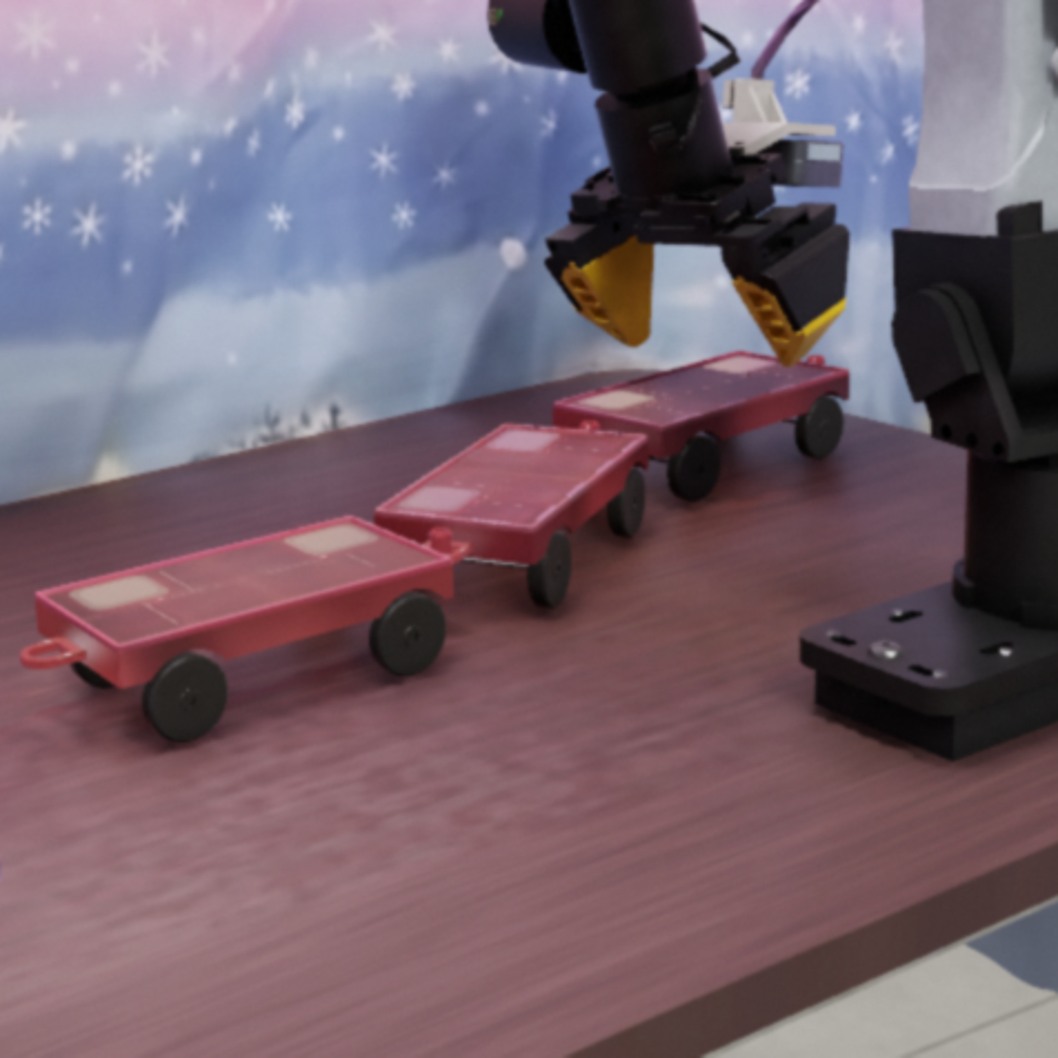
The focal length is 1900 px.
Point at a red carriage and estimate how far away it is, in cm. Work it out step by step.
Position in the image: (158, 605)
Opposite edges: (76, 675), (452, 583)
Span in the image = √((452 − 76)² + (675 − 583)²) = 387 px
Physical span ≈ 15.3 cm
Depth = focal length × physical span ÷ span in the image = 1900 × 15.3 ÷ 387 = 75.1 cm
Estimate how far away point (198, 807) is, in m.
0.65
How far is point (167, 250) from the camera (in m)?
0.99
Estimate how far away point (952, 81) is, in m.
0.68
